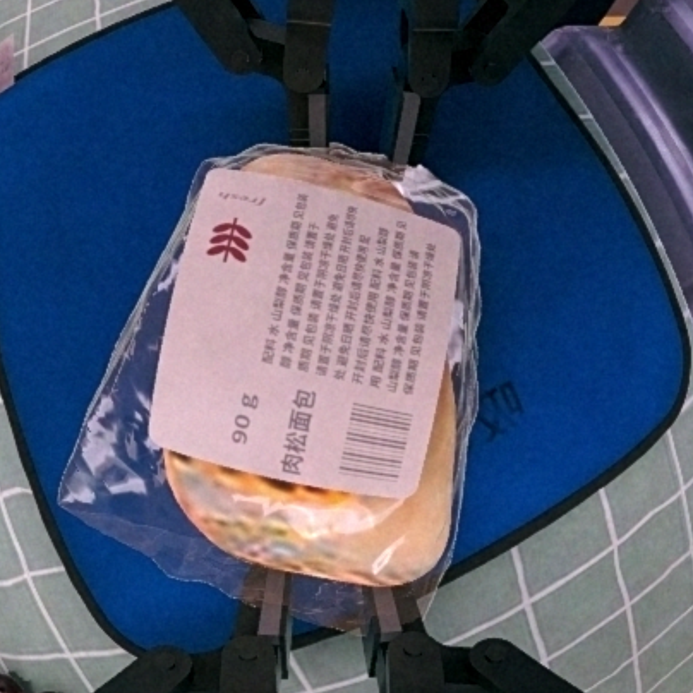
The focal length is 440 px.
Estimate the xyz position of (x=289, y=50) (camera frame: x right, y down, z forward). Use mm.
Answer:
(-15, -80, 102)

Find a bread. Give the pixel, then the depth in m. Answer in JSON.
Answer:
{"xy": [268, 433], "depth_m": 0.087}

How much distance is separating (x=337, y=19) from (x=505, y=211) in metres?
0.125

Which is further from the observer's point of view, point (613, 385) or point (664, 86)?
point (664, 86)

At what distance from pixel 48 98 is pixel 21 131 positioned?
0.85 inches

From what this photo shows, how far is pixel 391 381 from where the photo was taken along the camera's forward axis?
0.095 meters

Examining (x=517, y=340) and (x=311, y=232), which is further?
(x=517, y=340)

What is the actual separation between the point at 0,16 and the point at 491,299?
333 mm

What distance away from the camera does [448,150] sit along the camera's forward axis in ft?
0.560

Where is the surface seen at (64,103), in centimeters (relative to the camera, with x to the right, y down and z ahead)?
(-13.4, -11.1, 15.7)

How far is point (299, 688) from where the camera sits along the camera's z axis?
0.480 ft

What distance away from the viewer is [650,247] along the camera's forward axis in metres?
0.176

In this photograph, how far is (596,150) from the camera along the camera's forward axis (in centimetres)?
18.0

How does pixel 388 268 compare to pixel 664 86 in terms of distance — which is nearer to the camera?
pixel 388 268

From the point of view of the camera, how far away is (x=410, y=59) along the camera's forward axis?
0.105 metres

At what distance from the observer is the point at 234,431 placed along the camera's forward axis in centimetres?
8.7

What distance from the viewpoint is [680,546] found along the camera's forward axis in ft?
0.549
